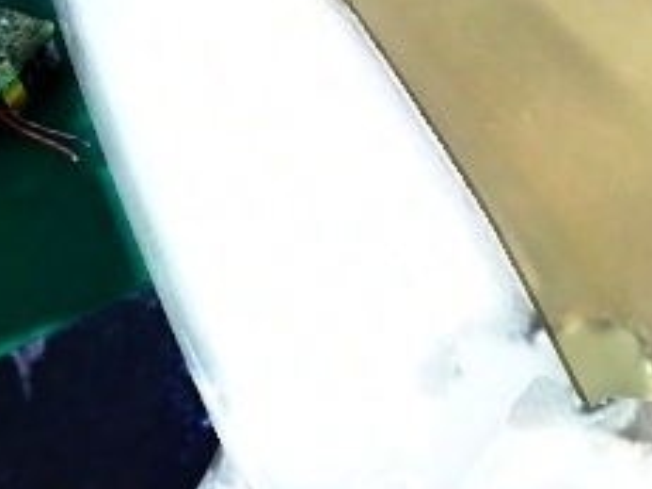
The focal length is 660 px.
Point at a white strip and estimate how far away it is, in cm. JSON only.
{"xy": [275, 255], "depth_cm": 12.6}
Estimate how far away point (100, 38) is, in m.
0.150
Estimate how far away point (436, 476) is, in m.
0.113
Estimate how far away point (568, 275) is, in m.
0.123
